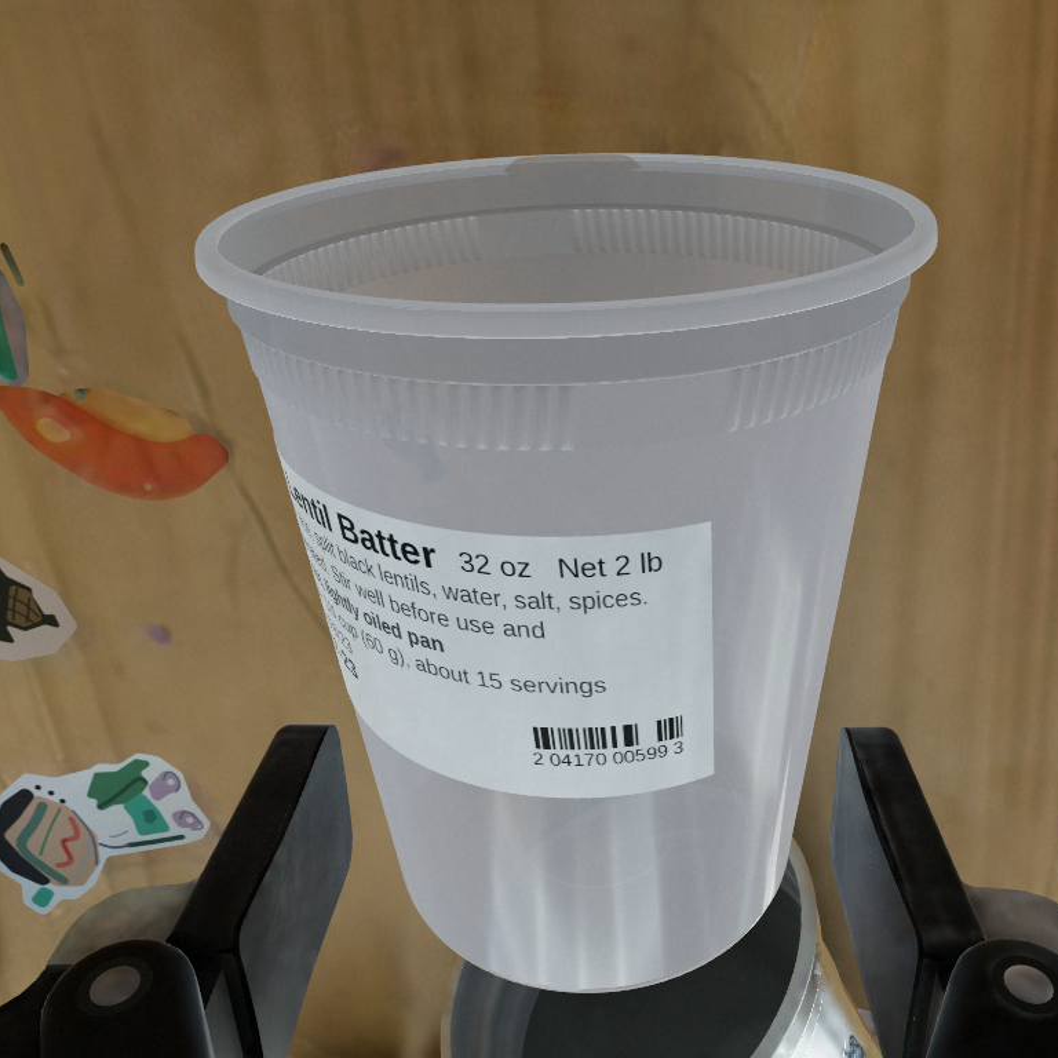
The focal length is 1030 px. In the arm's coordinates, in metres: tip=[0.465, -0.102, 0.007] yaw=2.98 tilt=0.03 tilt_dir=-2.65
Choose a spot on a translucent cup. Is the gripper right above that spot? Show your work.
Translucent cup: at (638, 510)
Where the gripper would land: (588, 699)
Offset right in the image ≈ 0.007 m
Offset up in the image ≈ 0.033 m
Image right, in the arm's axes = (cos(yaw), sin(yaw)) = (cos(2.98), sin(2.98)) = (-0.987, 0.161)
Image up, in the arm's axes = (-sin(yaw), cos(yaw)) = (-0.161, -0.987)
Move = offset right × image right + offset up × image up = 0.007 × (-0.987, 0.161) + 0.033 × (-0.161, -0.987) = (-0.012, -0.031) m
Goal = tip + move = (0.465, -0.102) + (-0.012, -0.031) = (0.453, -0.133) m
Length of the move = √((-0.012)² + (-0.031)²) = 0.033 m
Lined up (within 0.02 m)? 0.033 ≥ 0.02, so no
